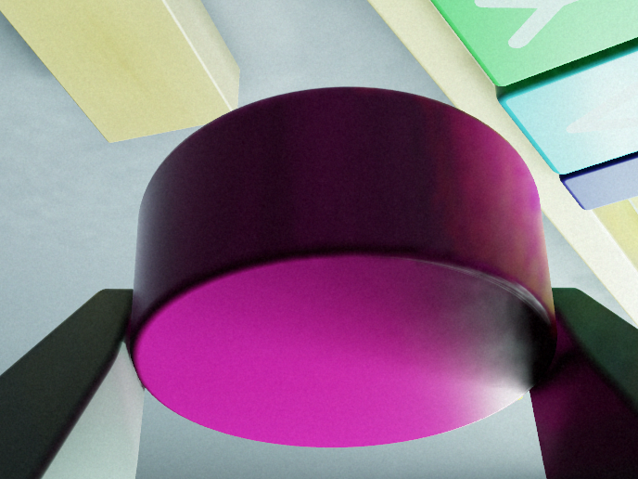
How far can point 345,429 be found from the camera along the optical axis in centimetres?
11.6

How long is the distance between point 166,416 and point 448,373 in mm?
316

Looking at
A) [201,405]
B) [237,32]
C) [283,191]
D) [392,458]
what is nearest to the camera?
[283,191]

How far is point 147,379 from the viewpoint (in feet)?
0.319

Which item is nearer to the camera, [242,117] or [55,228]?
[242,117]

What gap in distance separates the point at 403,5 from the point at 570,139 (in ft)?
0.135

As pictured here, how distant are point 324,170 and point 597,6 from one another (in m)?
0.086

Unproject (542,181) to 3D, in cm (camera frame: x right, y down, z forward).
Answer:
(4.4, -1.2, 19.8)

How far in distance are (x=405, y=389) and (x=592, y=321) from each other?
20 mm

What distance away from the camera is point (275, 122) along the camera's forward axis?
0.077 meters

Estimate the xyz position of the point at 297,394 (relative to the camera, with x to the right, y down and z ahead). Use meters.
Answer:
(-0.002, 0.016, 0.103)

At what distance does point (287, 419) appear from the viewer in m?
0.111

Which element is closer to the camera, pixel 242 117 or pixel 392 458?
pixel 242 117

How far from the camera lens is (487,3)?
0.144 metres

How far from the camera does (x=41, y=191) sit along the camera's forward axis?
9.90 inches

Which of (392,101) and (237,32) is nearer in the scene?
(392,101)

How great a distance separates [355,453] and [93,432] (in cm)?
37.3

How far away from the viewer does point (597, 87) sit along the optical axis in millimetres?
161

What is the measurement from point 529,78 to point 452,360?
8.0 cm

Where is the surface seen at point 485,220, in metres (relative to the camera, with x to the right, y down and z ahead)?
(0.013, -0.001, 0.077)

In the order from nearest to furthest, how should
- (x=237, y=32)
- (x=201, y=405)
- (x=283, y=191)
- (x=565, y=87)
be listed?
(x=283, y=191) < (x=201, y=405) < (x=565, y=87) < (x=237, y=32)

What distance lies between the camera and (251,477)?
18.63 inches

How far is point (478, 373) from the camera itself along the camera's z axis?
9.7 cm
